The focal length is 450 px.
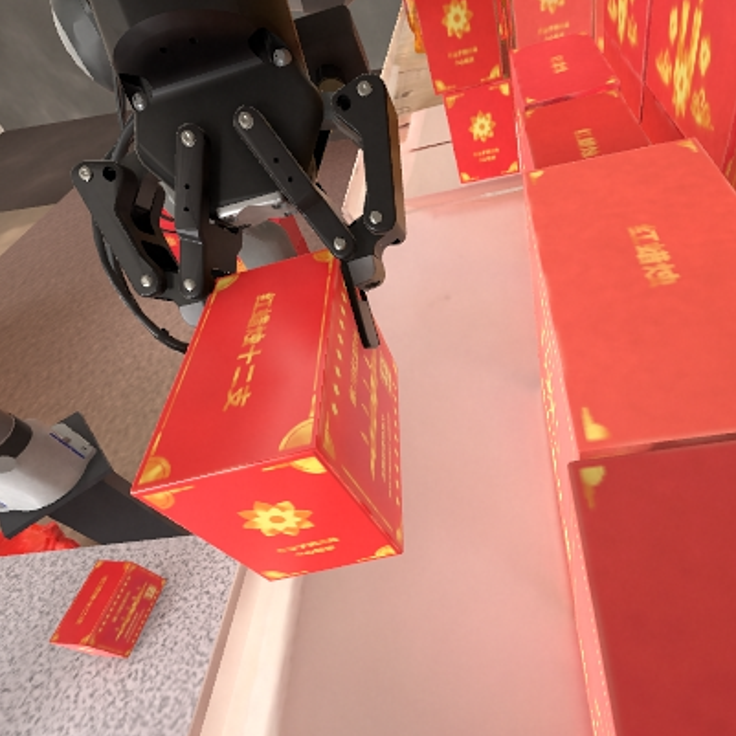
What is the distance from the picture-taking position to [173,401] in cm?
18.4

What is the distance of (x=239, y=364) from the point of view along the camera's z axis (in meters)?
0.187

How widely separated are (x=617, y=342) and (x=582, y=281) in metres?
0.028

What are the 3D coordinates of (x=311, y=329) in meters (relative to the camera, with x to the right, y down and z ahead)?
(-0.016, -0.009, 0.187)

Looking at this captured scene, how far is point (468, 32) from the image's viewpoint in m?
0.422

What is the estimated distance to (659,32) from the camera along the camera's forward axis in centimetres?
22.9

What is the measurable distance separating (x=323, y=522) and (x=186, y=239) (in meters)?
0.139

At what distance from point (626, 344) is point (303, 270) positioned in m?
0.150

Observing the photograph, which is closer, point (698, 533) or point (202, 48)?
point (698, 533)

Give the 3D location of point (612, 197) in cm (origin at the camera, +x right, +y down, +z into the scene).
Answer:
(8.8, -5.6, 15.5)

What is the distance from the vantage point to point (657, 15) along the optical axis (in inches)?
9.06

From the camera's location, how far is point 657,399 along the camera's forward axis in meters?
0.092

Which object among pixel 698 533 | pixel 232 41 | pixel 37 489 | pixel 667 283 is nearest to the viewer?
pixel 698 533

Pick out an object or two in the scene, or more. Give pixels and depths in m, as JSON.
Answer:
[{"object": "small red box", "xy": [459, 35], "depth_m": 0.426}, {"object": "large red box", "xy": [705, 283], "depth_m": 0.112}]

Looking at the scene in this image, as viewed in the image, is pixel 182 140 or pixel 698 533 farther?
pixel 182 140

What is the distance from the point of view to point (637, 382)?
98 mm

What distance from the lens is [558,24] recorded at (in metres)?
0.403

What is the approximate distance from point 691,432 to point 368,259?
15.8 cm
